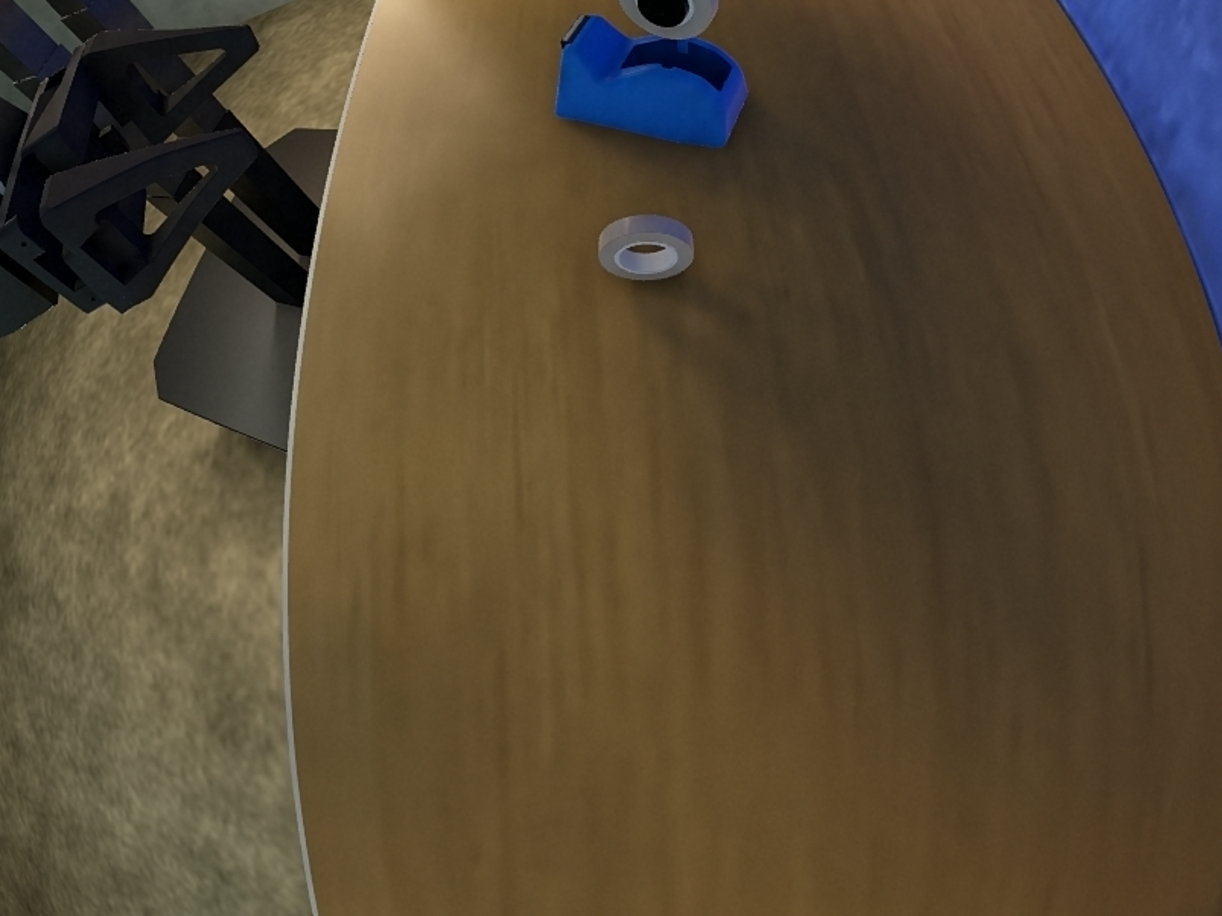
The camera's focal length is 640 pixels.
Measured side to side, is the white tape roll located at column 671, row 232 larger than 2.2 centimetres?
Yes.
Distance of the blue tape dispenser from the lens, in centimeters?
Looks like 30.3 centimetres.
